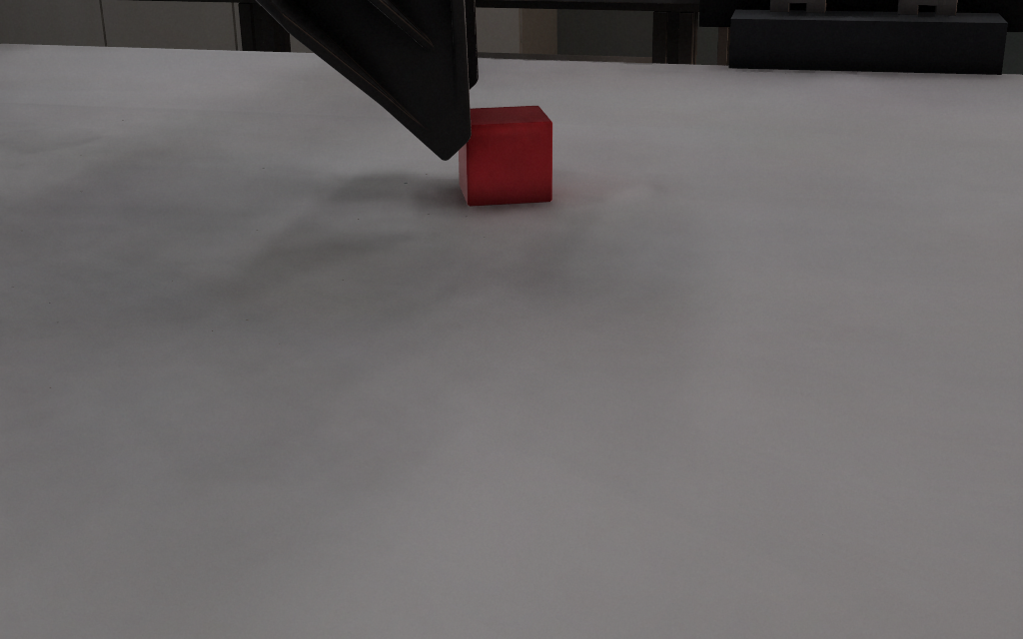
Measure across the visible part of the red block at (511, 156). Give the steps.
Real span ≈ 3.5 cm
Edge pixels: (458, 156), (552, 156)
Apparent span = 552 - 458 = 94 px
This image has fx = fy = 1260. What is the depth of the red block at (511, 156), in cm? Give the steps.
Depth = focal length * real span / apparent span = 1260 * 3.5 / 94 = 46.9 cm
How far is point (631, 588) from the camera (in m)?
0.214
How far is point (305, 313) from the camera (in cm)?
34.1
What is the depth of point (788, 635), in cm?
20.1
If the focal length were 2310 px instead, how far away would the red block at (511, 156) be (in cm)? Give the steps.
Depth = focal length * real span / apparent span = 2310 * 3.5 / 94 = 86.0 cm
